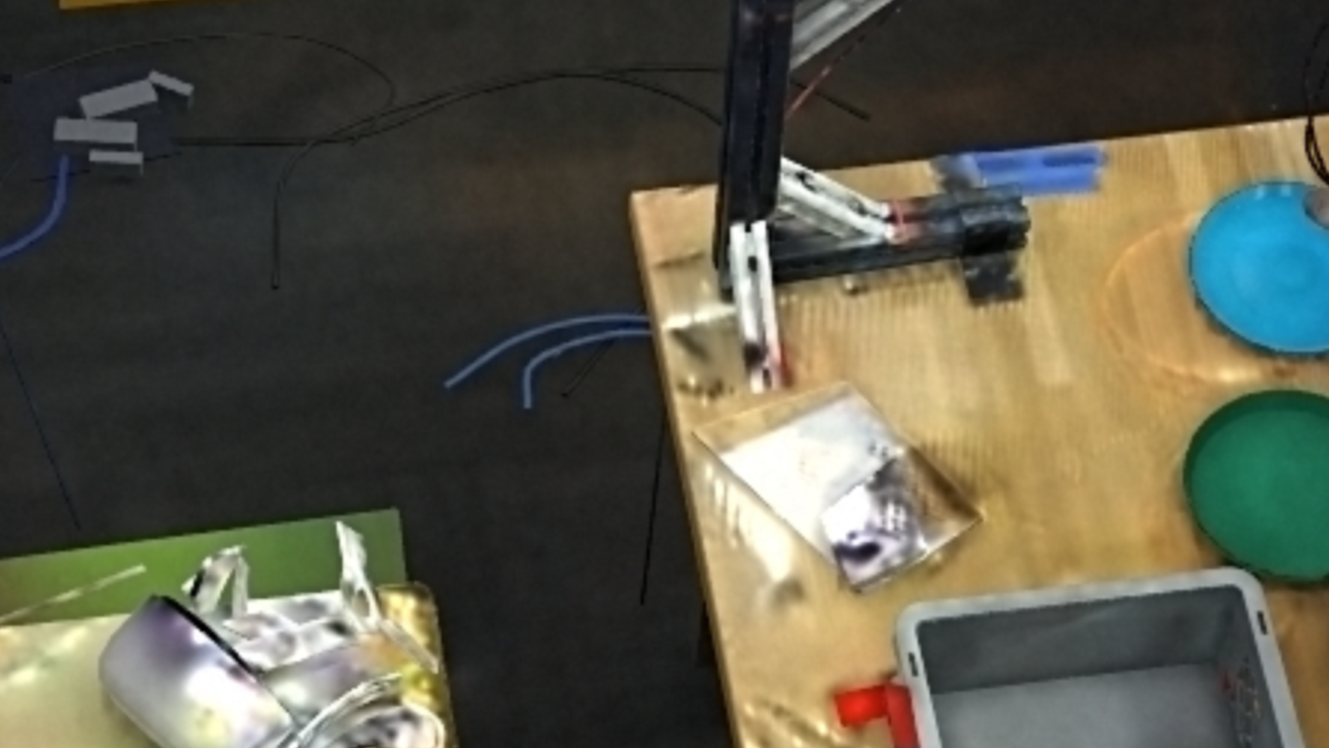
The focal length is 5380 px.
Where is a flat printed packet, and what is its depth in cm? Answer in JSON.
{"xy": [877, 514], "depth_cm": 444.5}
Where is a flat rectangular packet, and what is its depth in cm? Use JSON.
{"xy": [794, 457], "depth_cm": 449.1}
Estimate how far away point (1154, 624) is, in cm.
433.4
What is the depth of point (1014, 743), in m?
4.351
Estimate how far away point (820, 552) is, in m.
4.443
